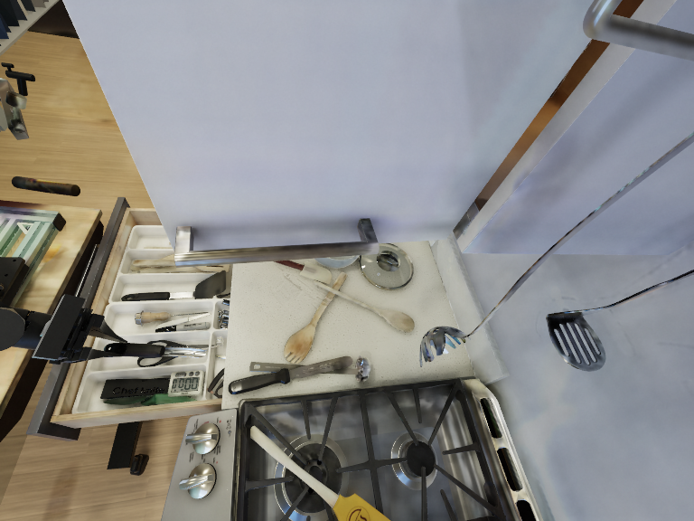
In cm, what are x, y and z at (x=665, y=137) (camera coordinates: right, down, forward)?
(25.7, -10.0, 24.7)

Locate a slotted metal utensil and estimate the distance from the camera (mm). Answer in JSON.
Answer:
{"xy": [576, 314], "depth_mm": 449}

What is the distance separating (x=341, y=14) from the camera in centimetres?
15.8

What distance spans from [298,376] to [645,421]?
617 millimetres

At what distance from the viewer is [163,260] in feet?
3.117

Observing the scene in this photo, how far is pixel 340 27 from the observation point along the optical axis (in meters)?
0.163

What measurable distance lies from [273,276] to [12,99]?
667 mm

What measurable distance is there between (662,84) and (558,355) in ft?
1.753

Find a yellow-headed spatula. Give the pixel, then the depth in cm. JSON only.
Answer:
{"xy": [363, 512], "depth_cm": 56.2}

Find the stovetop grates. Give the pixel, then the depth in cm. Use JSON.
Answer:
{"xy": [245, 442], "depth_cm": 59.5}

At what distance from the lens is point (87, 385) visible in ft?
2.417

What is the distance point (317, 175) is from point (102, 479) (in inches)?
65.64

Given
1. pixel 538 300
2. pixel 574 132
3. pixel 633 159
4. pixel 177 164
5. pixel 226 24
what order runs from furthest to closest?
pixel 538 300 > pixel 633 159 > pixel 574 132 > pixel 177 164 > pixel 226 24

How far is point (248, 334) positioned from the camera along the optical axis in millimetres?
759

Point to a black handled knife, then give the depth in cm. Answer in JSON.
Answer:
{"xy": [255, 380], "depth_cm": 68.5}

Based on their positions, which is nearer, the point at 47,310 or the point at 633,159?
the point at 633,159

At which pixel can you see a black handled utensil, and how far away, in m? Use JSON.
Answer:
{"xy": [160, 349], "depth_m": 0.609}

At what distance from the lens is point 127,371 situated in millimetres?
764

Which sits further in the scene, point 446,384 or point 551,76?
point 446,384

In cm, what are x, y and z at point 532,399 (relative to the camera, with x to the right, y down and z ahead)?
(39.9, 29.8, 65.7)

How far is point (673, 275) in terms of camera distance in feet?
1.395

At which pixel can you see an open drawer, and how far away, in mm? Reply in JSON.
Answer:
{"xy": [53, 408], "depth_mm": 658}

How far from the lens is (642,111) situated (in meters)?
0.224
